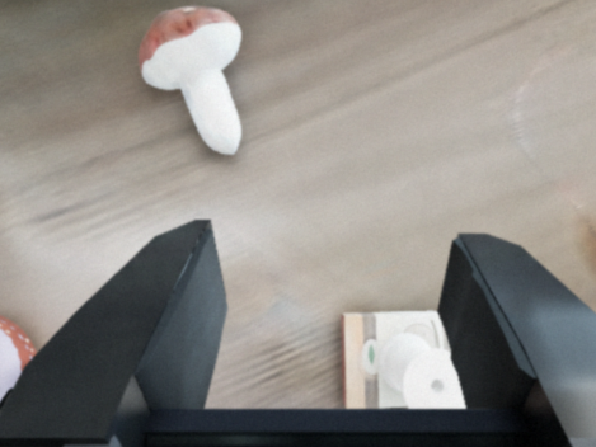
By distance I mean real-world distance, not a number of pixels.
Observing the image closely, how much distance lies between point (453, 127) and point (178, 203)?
17.7 cm

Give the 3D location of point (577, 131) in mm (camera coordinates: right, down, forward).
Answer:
(187, -62, 250)

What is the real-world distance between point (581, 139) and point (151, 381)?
0.962 ft

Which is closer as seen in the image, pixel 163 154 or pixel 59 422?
pixel 59 422

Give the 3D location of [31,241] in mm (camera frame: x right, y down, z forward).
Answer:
(-147, 9, 236)

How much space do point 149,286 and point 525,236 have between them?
23.9cm

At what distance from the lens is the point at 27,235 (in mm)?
236

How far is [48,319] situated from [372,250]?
18.2 centimetres

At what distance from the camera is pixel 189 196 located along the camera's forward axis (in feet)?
0.79

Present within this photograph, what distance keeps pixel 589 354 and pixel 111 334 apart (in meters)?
0.07

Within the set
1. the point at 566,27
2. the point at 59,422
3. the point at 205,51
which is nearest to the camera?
the point at 59,422

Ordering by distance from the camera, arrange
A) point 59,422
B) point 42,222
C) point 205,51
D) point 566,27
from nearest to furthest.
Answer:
point 59,422 < point 205,51 < point 42,222 < point 566,27

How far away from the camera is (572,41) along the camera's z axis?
258mm

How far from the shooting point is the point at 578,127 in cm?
25.0

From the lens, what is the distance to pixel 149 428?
2.31 inches

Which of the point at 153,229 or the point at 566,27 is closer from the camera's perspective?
the point at 153,229

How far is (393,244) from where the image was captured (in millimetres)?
239

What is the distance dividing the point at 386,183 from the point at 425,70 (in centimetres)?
8.2

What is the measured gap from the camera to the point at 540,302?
63 mm

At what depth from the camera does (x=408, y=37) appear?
10.06 inches

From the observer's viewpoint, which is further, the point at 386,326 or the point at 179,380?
the point at 386,326

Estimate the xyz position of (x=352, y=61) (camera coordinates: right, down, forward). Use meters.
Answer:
(0.036, -0.105, 0.253)

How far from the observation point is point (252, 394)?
0.746 feet
